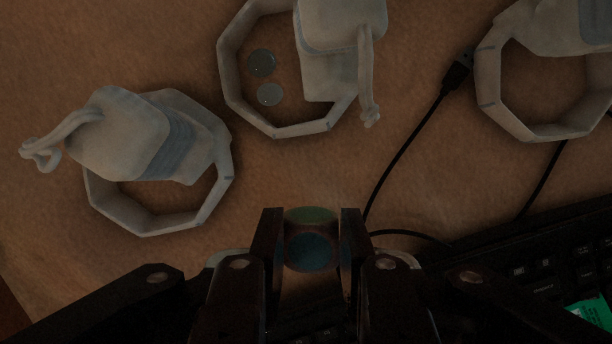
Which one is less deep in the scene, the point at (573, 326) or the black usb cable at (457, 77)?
The point at (573, 326), it seems.
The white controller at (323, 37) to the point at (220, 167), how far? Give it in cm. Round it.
I'd say 12 cm.
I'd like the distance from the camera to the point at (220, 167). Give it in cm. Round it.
The point at (220, 167) sits about 25 cm away.
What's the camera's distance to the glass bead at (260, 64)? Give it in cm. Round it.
27 cm.
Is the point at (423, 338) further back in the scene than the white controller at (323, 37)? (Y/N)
N
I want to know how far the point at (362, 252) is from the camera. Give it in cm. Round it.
Its depth is about 11 cm.
